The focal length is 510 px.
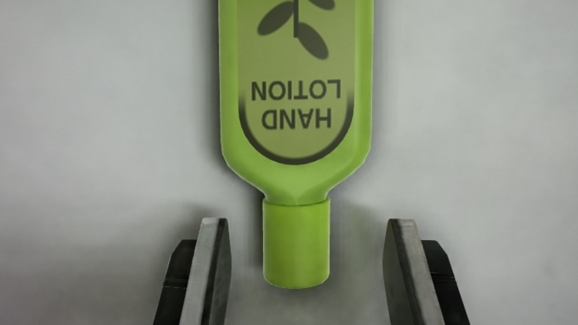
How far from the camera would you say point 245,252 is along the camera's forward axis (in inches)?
6.39

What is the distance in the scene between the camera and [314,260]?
14.3cm

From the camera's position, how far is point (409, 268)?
0.120 meters

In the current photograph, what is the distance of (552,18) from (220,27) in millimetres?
99

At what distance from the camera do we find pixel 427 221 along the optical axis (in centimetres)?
16.1

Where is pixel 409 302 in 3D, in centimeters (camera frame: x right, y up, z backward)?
(2.7, -3.1, -11.3)

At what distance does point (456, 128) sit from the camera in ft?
0.514

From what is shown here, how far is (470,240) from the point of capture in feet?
0.532

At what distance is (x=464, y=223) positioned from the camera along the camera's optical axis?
161mm

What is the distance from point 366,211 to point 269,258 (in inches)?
1.40

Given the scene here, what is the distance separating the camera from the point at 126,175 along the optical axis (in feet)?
0.520

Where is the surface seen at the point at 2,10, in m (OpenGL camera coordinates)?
(-0.085, 0.045, -0.151)

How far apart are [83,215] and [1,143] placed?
3.3cm

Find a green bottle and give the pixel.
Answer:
(302, 64)

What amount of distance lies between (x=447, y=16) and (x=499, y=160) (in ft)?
0.156

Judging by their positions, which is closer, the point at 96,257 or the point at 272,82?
the point at 272,82
